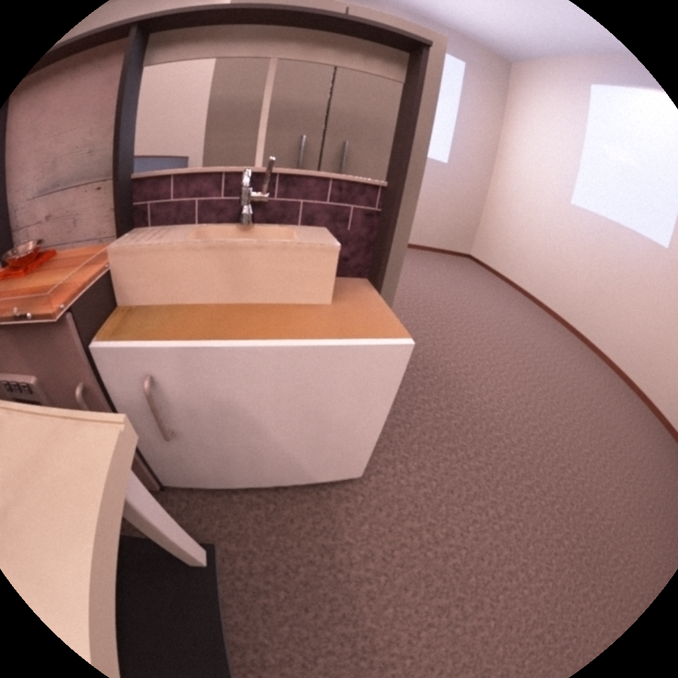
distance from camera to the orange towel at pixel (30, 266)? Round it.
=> around 26 cm
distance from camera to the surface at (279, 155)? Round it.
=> around 54 cm
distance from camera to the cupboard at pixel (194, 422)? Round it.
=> around 38 cm
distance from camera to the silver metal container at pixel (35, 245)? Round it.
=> around 30 cm
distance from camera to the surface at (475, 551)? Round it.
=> around 47 cm
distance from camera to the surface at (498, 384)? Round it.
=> around 101 cm
